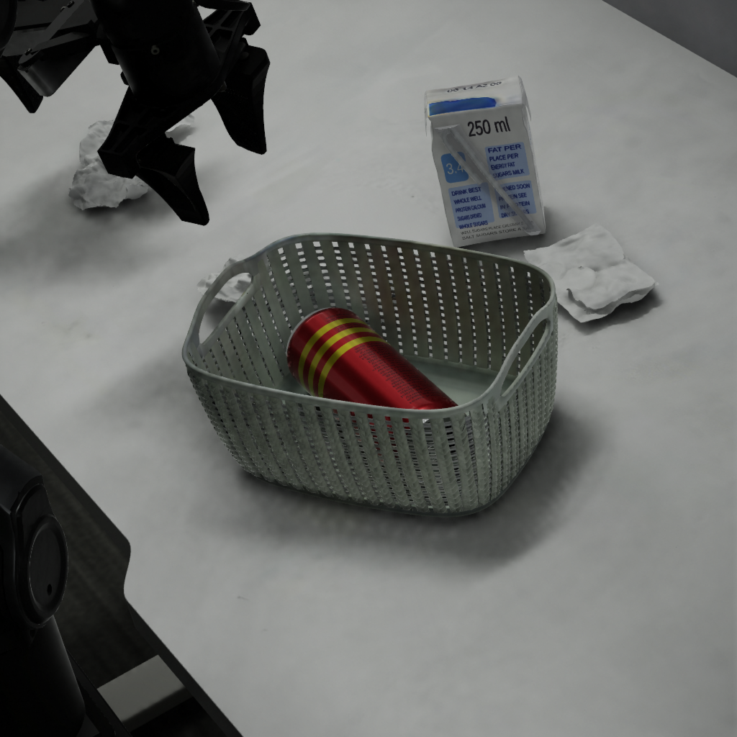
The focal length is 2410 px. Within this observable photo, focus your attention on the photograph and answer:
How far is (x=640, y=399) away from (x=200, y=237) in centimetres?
38.8

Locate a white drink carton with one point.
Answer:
(476, 132)

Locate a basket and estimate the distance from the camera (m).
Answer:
[286,440], 1.424 m

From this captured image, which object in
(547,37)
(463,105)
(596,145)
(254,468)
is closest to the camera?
(254,468)

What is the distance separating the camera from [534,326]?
139.4 cm

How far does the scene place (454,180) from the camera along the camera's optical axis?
1.608 meters

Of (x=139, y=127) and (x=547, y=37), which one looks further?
(x=547, y=37)

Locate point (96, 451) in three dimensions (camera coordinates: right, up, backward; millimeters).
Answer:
(-174, -53, -1544)

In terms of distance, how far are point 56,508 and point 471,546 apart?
1.364 metres

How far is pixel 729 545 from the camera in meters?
1.364

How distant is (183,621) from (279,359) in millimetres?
214

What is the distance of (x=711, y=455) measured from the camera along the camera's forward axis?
4.681 ft

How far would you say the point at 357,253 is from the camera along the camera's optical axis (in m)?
1.516

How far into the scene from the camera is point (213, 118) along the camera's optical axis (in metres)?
1.842

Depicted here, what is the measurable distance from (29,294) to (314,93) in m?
0.290

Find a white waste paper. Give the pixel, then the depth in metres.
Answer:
(588,291), 1.558 metres

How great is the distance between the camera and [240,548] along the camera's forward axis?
4.734 feet

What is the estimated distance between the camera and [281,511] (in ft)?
4.799

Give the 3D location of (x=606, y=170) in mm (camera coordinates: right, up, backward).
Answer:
(166, 139, -1684)

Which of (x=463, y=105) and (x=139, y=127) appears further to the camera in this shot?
(x=463, y=105)
